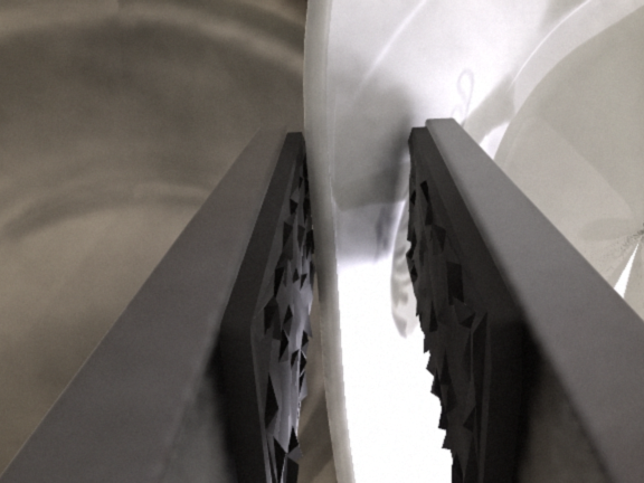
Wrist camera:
I'd like the distance from the camera to point (233,320).
[A] 40 mm [B] 323 mm [C] 81 mm [D] 161 mm
Answer: A
what depth is point (196,72) at
[A] 495 mm [B] 140 mm [C] 263 mm
Answer: B
I'd like the distance from the camera to point (117,230).
[A] 98 mm [B] 214 mm [C] 145 mm [D] 316 mm
Answer: C
When you look at this photo, can you tell me which of the two, point (325,29) or point (179,196), is positioned farther away from the camera that took it?
[A] point (325,29) [B] point (179,196)
Answer: B
